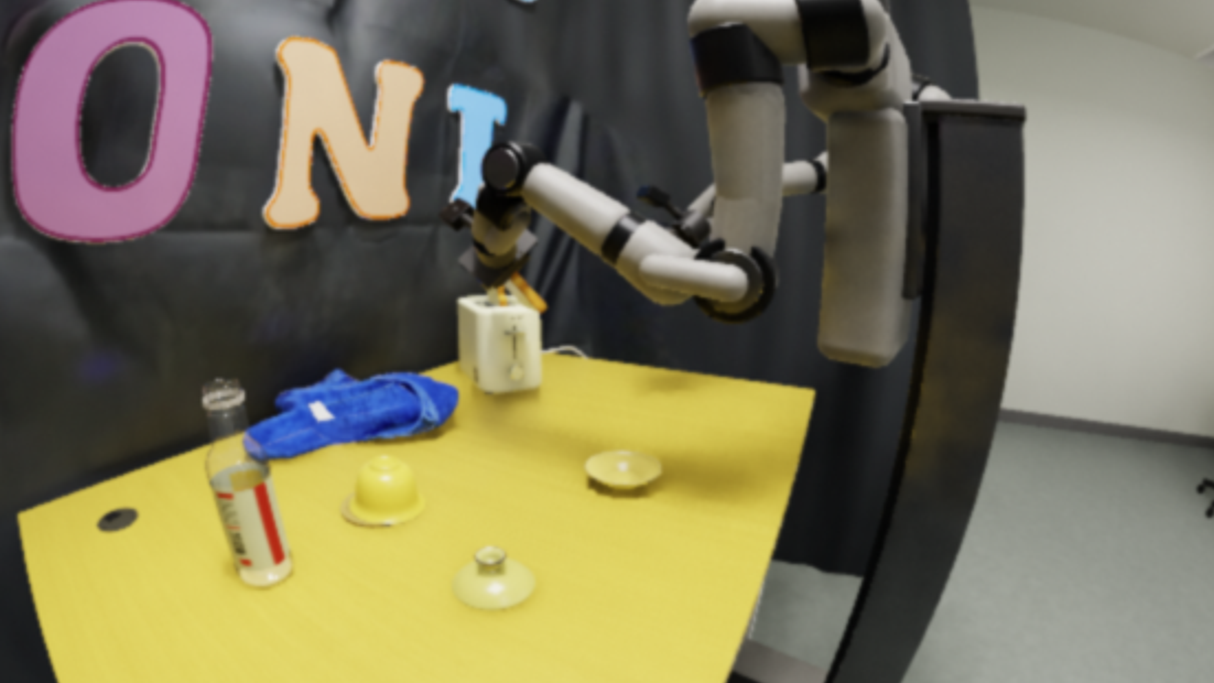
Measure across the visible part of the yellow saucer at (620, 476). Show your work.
Physical size ≈ 9.3 cm
Opposite edges: (586, 470), (660, 470)
Apparent size = 660 - 586 = 74 px
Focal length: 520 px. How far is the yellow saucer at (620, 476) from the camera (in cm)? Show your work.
Distance from the camera = focal length · physical size / apparent size = 520 · 9.3 / 74 = 65.4 cm
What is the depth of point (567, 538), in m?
0.51
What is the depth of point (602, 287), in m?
1.59
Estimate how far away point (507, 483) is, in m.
0.63
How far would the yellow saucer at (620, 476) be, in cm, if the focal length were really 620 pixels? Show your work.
Distance from the camera = focal length · physical size / apparent size = 620 · 9.3 / 74 = 77.9 cm
